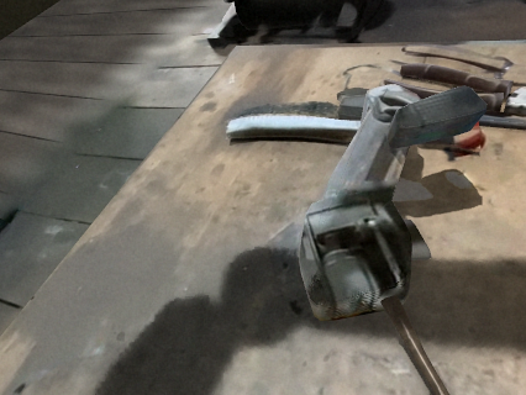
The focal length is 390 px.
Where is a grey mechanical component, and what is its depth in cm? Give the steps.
Pixel: (348, 249)
Edge pixels: (335, 320), (420, 98)
Span in pixels = sqrt((420 - 335)^2 + (320 - 98)^2) = 238 px
Physical span: about 17.2 cm
Distance from the camera = focal length * physical span / span in pixels = 390 * 17.2 / 238 = 28.2 cm
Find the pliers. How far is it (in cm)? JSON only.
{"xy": [435, 74], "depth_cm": 42.9}
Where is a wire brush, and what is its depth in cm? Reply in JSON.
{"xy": [267, 122], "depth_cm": 44.0}
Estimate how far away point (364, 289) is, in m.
0.263
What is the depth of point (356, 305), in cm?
27.2
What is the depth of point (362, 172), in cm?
30.5
